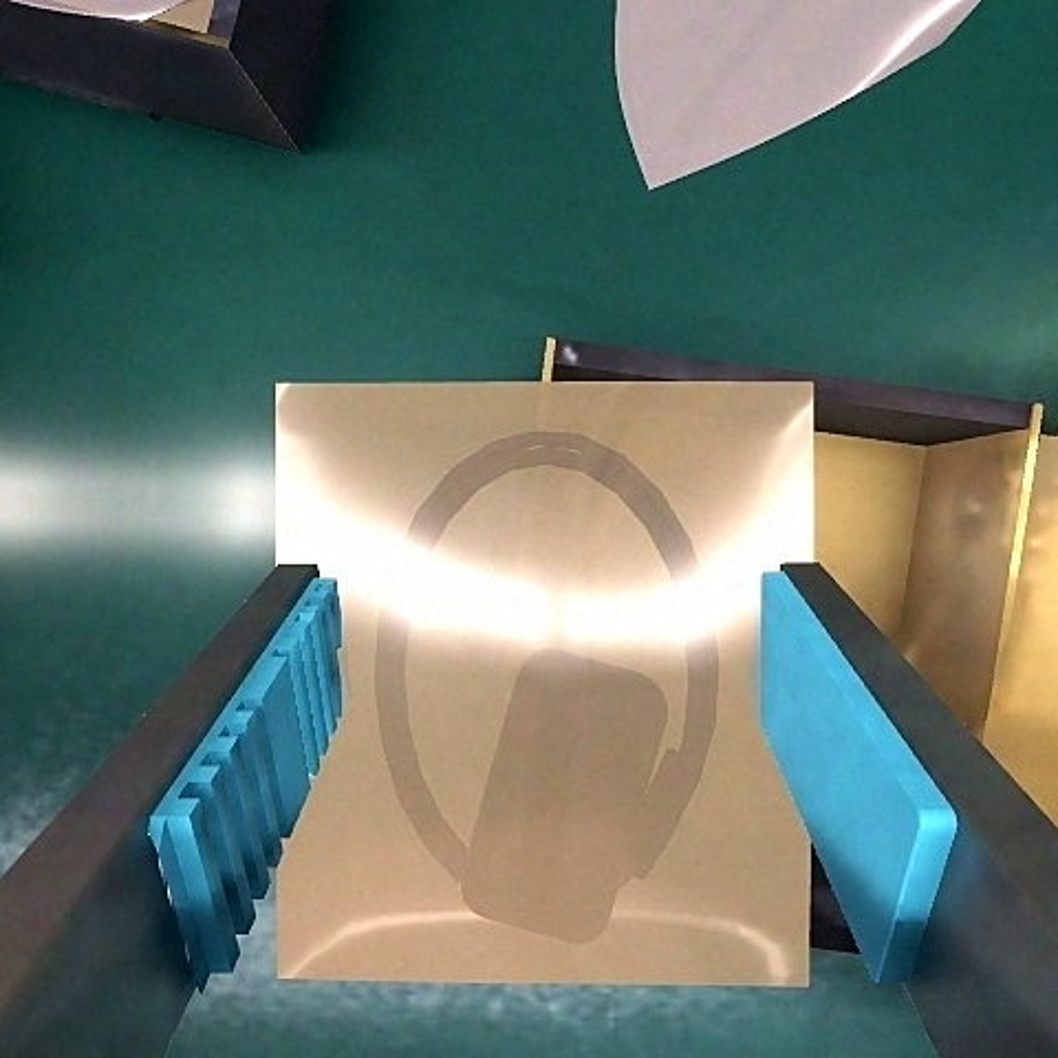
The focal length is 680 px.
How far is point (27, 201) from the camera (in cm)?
15.6
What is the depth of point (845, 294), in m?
0.16
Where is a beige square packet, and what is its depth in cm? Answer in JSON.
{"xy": [492, 613], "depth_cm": 9.7}
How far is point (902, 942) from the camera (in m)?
0.06
